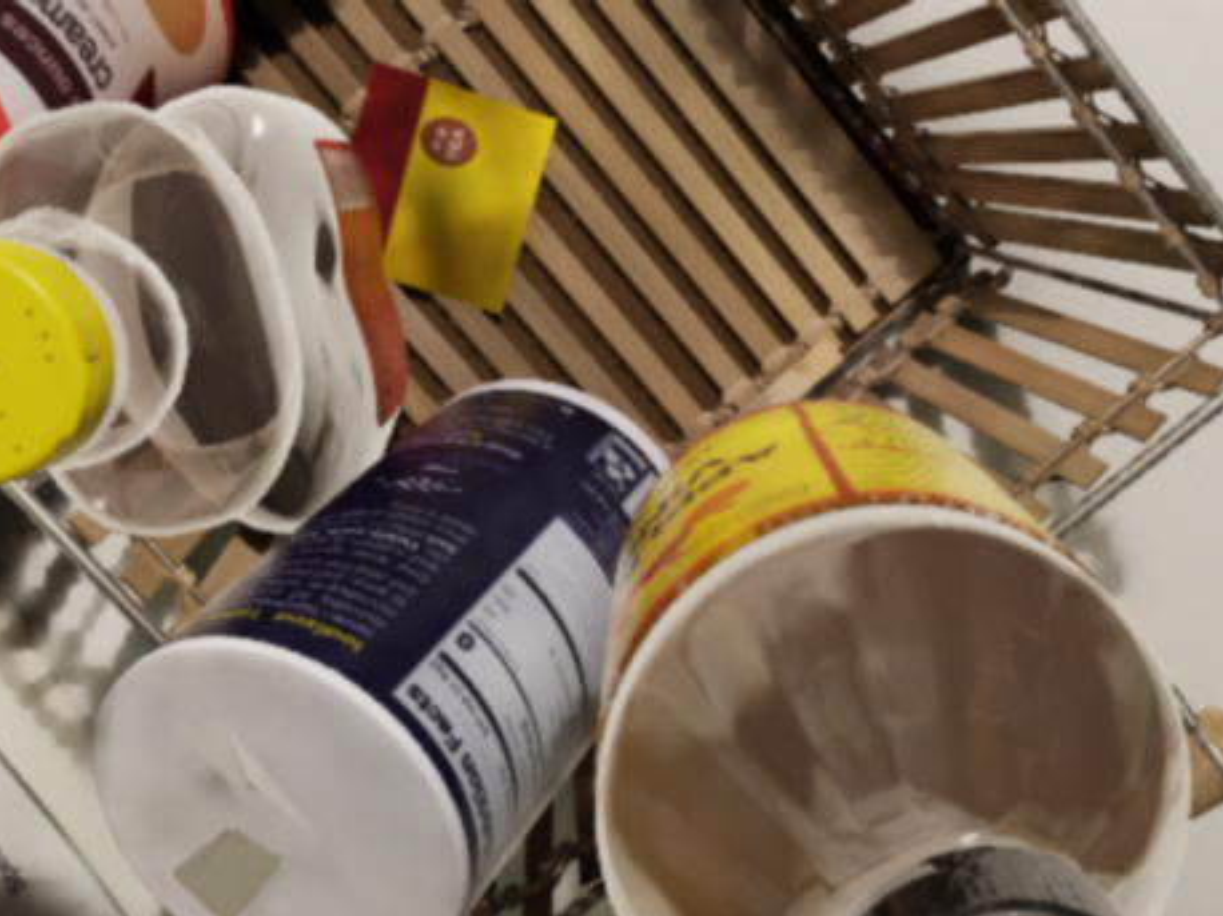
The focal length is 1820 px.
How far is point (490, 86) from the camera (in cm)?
48.5
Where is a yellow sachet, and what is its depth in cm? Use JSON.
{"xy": [420, 137], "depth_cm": 48.7}
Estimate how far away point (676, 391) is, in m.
0.507
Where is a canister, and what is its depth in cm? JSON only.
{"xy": [348, 762], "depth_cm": 34.9}
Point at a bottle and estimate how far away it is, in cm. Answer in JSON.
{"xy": [786, 663], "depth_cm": 18.9}
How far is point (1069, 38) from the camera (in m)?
0.495
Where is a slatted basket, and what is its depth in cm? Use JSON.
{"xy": [794, 206], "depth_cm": 49.8}
